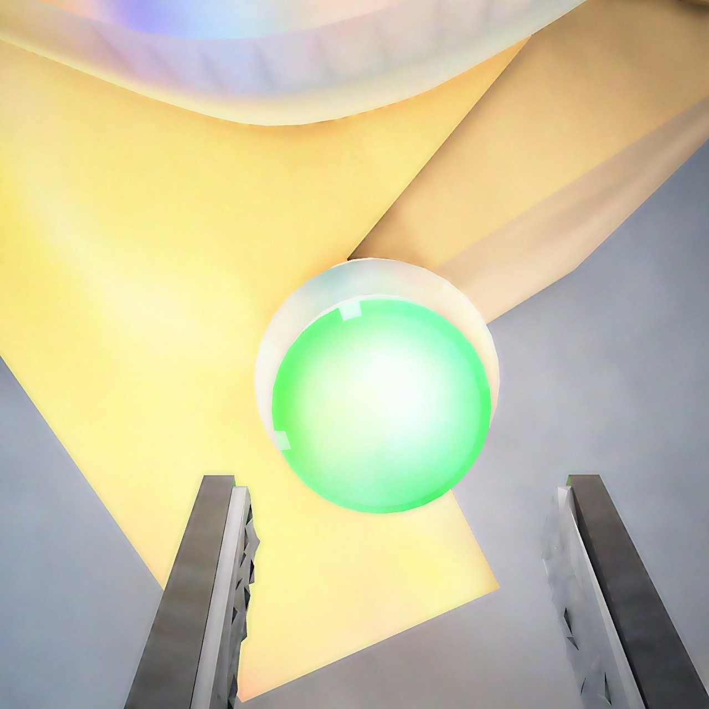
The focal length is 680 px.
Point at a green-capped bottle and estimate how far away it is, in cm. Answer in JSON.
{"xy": [388, 432], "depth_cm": 15.5}
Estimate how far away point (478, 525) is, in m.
0.91
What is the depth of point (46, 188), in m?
0.26
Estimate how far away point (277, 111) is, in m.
0.17
